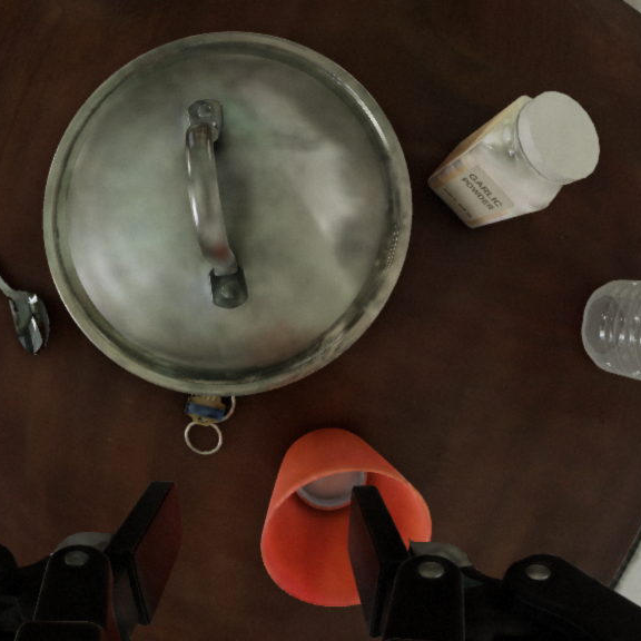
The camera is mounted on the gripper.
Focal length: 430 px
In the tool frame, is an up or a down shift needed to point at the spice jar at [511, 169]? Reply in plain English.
To aim directly at the spice jar at [511, 169], the end effector must shift, in its own frame, up.
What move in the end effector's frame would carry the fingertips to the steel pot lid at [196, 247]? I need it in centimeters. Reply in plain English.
The hand-frame displacement from the fingertips to the steel pot lid at [196, 247] is 3.7 centimeters to the left, 8.0 centimeters up and 9.5 centimeters forward.
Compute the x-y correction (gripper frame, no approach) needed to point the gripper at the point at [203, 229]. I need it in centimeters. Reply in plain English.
To line the gripper up with the point at [203, 229] in its own frame, it should move 2.6 centimeters to the left and 8.3 centimeters up.
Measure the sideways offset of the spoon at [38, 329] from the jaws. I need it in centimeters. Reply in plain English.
Laterally, the spoon at [38, 329] lies away from the gripper tips by 14.6 centimeters to the left.
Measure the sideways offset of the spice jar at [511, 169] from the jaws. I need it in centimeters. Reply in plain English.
Laterally, the spice jar at [511, 169] lies away from the gripper tips by 10.3 centimeters to the right.
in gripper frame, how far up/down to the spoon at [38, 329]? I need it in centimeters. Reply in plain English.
For the arm to point straight at the spoon at [38, 329], its up/down shift in the gripper frame is 3.7 centimeters up.
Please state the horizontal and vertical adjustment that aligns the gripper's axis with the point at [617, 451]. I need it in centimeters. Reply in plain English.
Aligning the claw with the point at [617, 451] in gripper coordinates takes 26.8 centimeters to the right and 6.3 centimeters down.
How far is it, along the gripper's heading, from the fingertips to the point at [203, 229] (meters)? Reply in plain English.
The gripper's remaining advance to be level with the point at [203, 229] is 0.055 meters.
